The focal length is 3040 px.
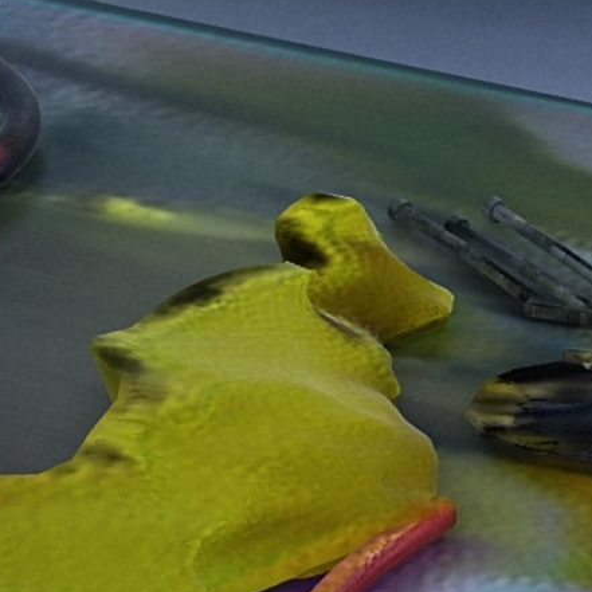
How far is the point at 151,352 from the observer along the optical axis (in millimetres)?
1142

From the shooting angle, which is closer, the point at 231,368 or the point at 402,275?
the point at 231,368

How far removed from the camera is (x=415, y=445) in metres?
1.115

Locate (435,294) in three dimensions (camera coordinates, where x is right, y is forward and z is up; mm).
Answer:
(57, 1238, 1)

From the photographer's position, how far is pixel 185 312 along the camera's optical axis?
46.70 inches

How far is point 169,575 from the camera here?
41.18 inches

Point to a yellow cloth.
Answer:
(294, 383)

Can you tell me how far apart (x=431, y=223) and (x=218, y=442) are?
241mm

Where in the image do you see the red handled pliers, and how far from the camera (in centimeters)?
(388, 549), 105.9 centimeters

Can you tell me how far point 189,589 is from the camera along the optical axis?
1.039 m

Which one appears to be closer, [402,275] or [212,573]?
[212,573]

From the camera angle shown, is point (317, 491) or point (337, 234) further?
point (337, 234)

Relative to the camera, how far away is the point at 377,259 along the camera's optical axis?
4.046ft

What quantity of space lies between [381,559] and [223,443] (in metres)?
0.082

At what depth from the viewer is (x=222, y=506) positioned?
1070mm

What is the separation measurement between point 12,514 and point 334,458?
117 mm

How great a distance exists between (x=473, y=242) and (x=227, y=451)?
0.239 metres

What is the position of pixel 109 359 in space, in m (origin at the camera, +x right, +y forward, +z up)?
(-0.070, 1.140, -0.024)

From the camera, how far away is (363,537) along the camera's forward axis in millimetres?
1065
